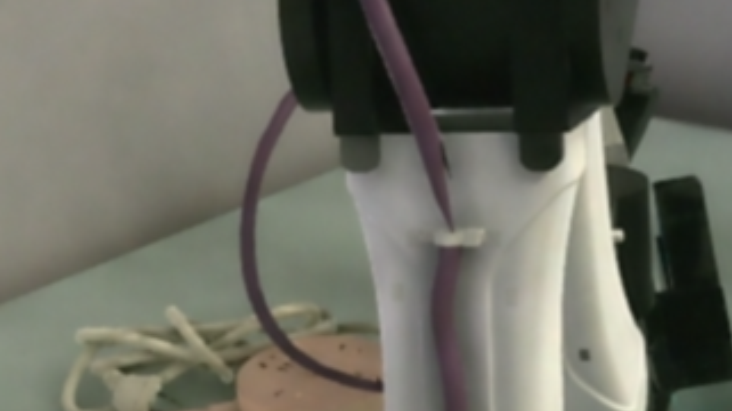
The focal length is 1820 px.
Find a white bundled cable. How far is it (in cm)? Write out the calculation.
Pixel: (220, 336)
Edges: (64, 387), (249, 340)
Span in the image = sqrt((249 - 64)**2 + (387 - 340)**2) = 191 px
True span ~ 12.5 cm
Distance = focal length * true span / span in the image = 1820 * 12.5 / 191 = 119.1 cm
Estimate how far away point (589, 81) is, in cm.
49.7
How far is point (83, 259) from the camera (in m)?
1.401
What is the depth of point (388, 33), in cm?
48.9
